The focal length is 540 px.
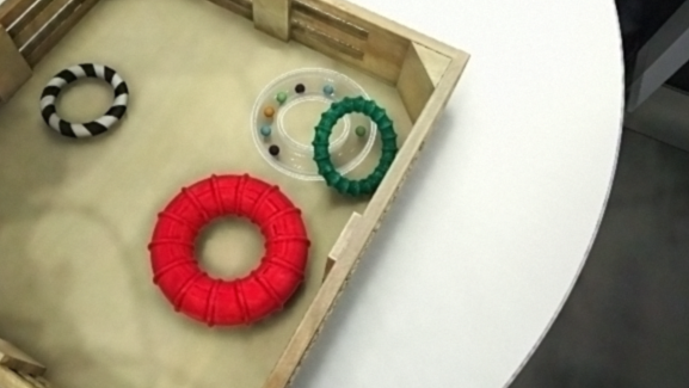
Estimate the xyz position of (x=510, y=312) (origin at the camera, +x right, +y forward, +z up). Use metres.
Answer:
(0.098, 0.336, -0.071)

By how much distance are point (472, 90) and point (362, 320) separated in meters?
0.19

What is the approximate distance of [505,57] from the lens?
0.42 m

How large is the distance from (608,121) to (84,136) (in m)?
0.37

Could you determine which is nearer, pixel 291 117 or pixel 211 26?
pixel 291 117

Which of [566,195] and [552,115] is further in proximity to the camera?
[552,115]

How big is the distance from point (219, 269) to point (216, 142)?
0.297 feet

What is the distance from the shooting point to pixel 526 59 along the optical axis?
1.386 feet

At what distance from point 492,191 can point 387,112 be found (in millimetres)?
89

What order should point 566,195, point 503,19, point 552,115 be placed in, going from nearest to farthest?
1. point 566,195
2. point 552,115
3. point 503,19

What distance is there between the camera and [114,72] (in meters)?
0.36

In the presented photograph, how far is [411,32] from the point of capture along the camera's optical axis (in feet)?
1.15

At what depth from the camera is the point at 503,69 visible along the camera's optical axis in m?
0.42

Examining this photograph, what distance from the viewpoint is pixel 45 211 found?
1.068 feet

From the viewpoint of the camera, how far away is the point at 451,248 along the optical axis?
1.145 ft

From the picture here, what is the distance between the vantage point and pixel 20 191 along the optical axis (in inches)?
12.97

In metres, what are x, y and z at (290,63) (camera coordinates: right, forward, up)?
(-0.041, 0.395, 0.096)

